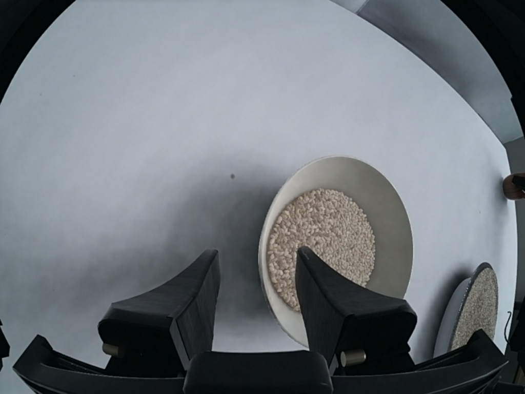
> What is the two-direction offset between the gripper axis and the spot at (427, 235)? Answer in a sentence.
Move the gripper 0.213 m to the right and 0.051 m down.
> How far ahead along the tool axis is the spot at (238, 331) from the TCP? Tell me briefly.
That'd be 0.015 m.
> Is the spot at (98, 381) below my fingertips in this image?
Yes.
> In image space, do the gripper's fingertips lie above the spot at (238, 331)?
Yes.
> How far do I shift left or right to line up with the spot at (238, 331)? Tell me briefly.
About 0.016 m to the left, I think.
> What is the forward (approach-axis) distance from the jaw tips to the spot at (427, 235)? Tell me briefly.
0.116 m forward.
